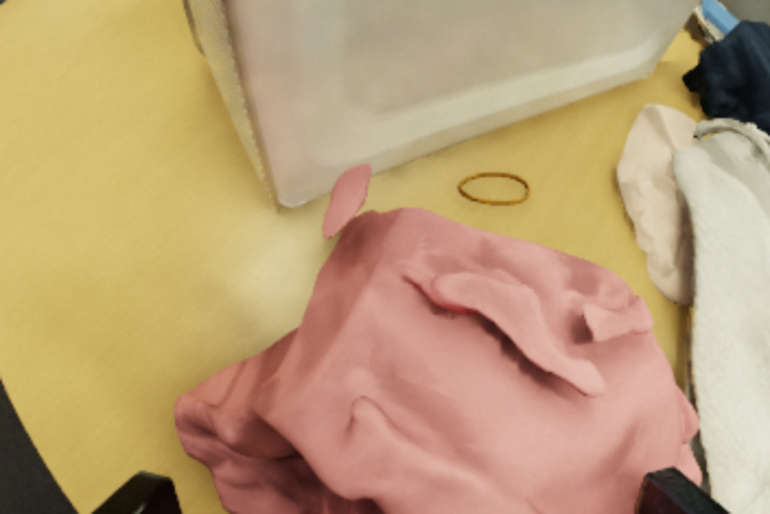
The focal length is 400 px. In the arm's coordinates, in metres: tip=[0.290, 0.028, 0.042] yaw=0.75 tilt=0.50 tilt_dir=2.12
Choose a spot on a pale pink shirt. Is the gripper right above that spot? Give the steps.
Pale pink shirt: pixel (670, 254)
Spot straight below the gripper: (380, 465)
Gap right in the picture ≈ 0.184 m
Gap up in the picture ≈ 0.106 m
Picture right, in the arm's axes = (cos(yaw), sin(yaw)) = (cos(0.75), sin(0.75)) = (0.732, 0.682)
Picture up, in the arm's axes = (-sin(yaw), cos(yaw)) = (-0.682, 0.732)
Move = gap right · picture right + gap up · picture up = 0.184 · (0.732, 0.682) + 0.106 · (-0.682, 0.732) = (0.062, 0.203) m
New position = tip + move = (0.290, 0.028) + (0.062, 0.203) = (0.352, 0.231) m
Distance to move = √(0.062² + 0.203²) = 0.212 m
Lined up (within 0.02 m)? 0.212 ≥ 0.02, so no
